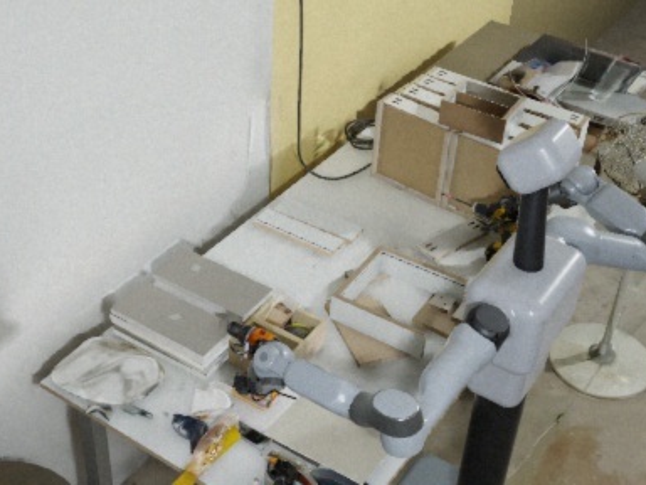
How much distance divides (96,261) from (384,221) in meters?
0.956

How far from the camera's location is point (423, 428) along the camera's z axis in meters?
2.013

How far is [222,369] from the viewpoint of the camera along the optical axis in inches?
106.88

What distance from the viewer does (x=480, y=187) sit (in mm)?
3240

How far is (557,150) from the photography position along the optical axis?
2.163 meters

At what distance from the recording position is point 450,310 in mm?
2926

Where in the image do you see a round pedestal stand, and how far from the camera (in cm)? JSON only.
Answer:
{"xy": [594, 364], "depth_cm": 401.4}

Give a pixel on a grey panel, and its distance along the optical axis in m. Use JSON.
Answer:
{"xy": [185, 327], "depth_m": 2.707}

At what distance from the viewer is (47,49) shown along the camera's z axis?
7.875 ft

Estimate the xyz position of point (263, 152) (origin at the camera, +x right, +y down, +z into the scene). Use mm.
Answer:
(-206, -310, 3444)

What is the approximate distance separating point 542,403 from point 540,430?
0.465 ft

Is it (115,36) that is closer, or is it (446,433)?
(115,36)

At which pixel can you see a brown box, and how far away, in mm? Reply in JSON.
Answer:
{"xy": [463, 115], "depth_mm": 3163}

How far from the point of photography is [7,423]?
2.824m

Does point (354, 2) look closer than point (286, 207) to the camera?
No

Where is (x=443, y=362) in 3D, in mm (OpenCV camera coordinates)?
(255, 255, 2128)

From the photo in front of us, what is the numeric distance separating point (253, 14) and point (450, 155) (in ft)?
2.530

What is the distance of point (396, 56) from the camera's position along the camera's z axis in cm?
404.1

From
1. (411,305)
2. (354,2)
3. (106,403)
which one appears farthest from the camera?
(354,2)

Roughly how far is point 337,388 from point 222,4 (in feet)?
4.396
